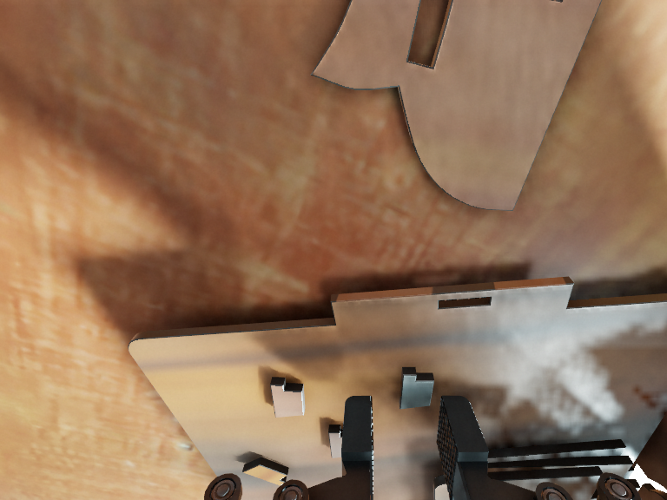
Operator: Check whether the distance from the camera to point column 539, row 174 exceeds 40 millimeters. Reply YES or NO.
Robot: YES
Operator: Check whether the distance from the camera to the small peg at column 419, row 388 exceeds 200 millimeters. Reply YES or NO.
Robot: NO
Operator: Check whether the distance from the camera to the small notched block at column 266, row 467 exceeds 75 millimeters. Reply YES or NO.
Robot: YES
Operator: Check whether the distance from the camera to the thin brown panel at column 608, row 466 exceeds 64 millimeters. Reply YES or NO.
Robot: YES
